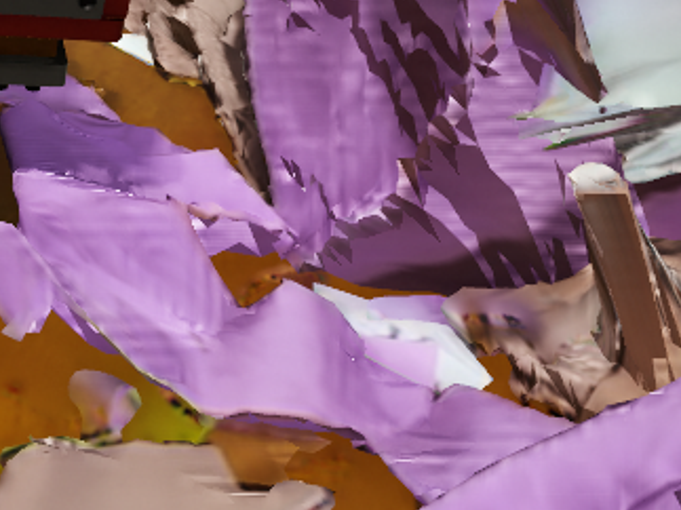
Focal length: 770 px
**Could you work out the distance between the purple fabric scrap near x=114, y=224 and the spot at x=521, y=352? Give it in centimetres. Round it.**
Close to 14 cm.

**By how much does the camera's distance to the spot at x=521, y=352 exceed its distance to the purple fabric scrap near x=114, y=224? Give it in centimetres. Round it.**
Around 6 cm, I think.

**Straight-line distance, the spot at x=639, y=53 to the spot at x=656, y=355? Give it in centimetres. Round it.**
Just about 9 cm.

